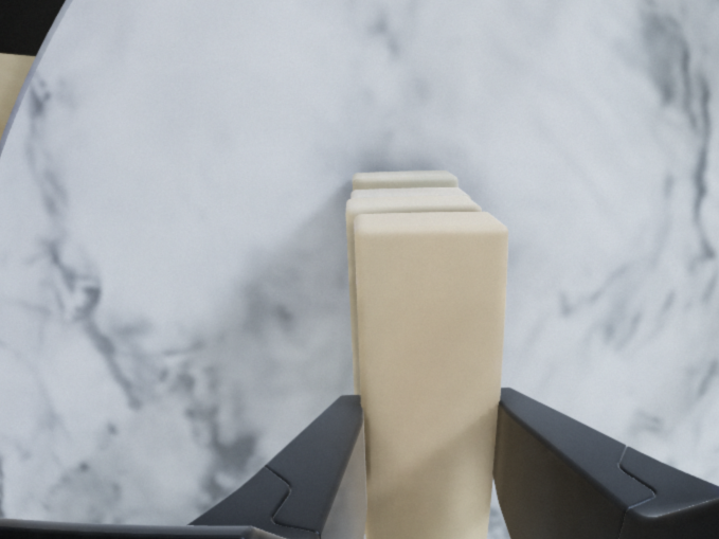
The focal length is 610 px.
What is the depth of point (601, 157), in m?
0.144
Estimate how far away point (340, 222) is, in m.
0.153
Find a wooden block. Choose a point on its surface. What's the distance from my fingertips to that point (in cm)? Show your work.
Where the fingertips would meet: at (421, 419), depth ~ 11.2 cm
Wooden block: at (436, 403), depth ~ 10.0 cm
Forward = object depth - fingertip depth = 10.0 - 11.2 = -1.2 cm
Right of the fingertips ~ 0.1 cm
Down from the fingertips ~ -0.4 cm
Total distance = sqrt(forward**2 + right**2 + down**2) = sqrt((-1.2)**2 + 0.1**2 + (-0.4)**2) = 1.3 cm
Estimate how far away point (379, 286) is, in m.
0.092
